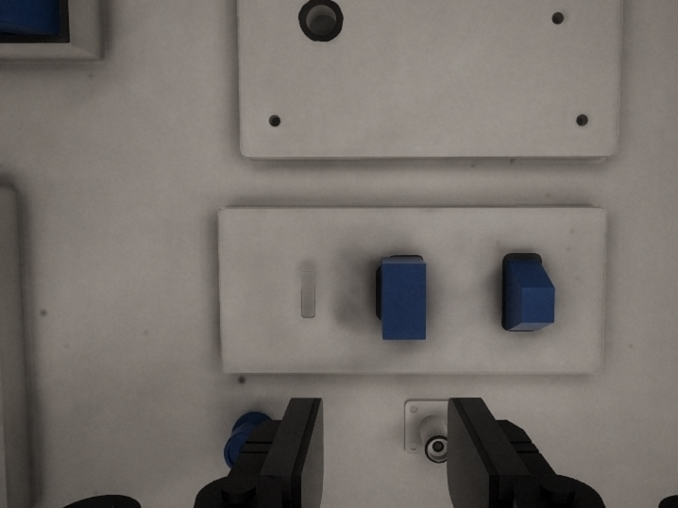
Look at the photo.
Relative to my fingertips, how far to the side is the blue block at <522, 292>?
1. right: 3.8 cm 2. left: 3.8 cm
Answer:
1
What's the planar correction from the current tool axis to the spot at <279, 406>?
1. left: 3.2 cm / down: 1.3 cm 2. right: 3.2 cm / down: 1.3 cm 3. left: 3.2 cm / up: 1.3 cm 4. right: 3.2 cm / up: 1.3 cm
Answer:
1
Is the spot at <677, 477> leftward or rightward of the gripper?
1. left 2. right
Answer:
2
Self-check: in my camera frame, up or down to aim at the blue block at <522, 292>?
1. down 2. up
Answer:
2
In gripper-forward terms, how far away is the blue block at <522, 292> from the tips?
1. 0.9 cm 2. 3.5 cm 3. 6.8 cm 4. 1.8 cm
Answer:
2
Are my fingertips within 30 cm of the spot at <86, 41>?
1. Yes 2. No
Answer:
1
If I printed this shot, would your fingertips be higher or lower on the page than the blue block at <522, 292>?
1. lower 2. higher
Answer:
1
